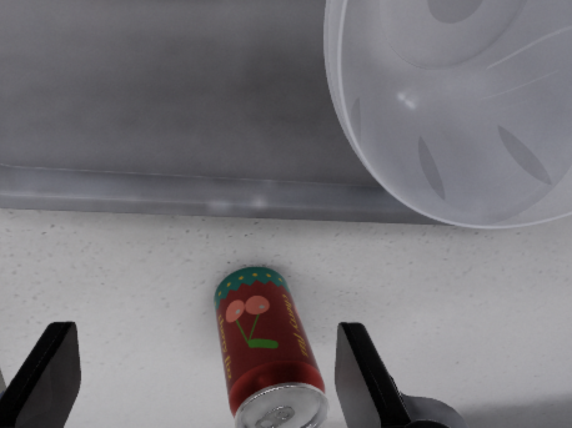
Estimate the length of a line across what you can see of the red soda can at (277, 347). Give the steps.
Actual size ≈ 5.5 cm
Endpoints: (221, 356), (309, 342)
Size in the image = √((309 - 221)² + (356 - 342)²) = 89 px
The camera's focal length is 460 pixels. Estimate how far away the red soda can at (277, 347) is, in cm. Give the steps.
Depth = focal length × actual size / size in the image = 460 × 5.5 / 89 = 28.4 cm
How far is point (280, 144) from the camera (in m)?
0.289
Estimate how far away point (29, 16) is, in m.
0.234
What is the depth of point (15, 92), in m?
0.251
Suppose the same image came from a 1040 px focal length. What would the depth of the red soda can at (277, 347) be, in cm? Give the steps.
Depth = focal length × actual size / size in the image = 1040 × 5.5 / 89 = 64.3 cm
